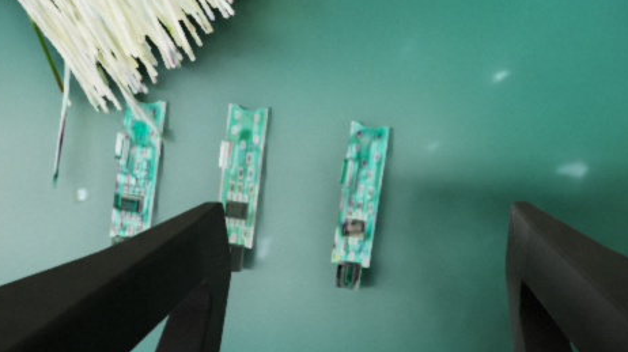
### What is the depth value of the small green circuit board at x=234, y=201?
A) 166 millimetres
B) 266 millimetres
A

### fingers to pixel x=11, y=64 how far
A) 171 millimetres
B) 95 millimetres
B

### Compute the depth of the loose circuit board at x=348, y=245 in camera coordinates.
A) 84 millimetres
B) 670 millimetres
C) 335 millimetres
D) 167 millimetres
D

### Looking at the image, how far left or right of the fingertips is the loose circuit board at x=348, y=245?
Left by 6 millimetres

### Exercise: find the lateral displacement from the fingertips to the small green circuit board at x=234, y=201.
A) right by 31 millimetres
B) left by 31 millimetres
B

